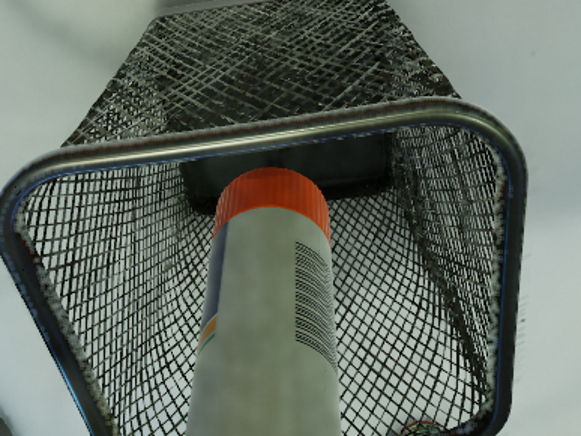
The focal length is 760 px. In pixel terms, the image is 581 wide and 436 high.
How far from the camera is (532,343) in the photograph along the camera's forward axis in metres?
0.317

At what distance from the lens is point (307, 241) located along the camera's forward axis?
0.514ft

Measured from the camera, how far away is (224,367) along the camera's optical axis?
12.6 centimetres

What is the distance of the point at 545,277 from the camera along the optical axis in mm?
297

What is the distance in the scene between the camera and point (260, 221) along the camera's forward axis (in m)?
0.158

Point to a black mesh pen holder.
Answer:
[341,127]

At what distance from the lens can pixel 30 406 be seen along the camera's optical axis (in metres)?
0.331

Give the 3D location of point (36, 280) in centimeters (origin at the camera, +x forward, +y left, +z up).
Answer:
(14.9, 5.0, -1.2)

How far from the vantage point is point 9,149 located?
258 millimetres

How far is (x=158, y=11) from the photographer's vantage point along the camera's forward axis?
0.754ft
